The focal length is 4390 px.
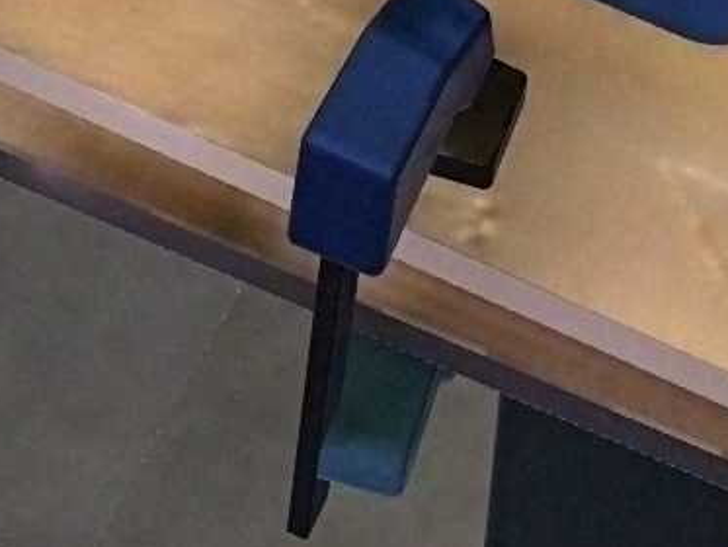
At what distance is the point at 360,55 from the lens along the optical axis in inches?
27.20

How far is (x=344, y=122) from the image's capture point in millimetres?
685

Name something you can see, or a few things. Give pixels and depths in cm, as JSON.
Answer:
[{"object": "blue clamp", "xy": [350, 215], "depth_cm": 69.1}]

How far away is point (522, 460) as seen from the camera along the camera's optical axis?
39.19 inches

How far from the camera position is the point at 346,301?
71.8 cm

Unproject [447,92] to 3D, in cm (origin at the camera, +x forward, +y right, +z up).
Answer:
(69.8, 1.3, 2.9)

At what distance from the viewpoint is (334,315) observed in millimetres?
714

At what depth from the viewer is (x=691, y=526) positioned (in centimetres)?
98.2

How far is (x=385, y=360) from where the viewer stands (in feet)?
2.476

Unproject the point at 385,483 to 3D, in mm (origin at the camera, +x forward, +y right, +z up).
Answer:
(751, 4, -36)

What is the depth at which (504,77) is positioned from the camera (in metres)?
0.729
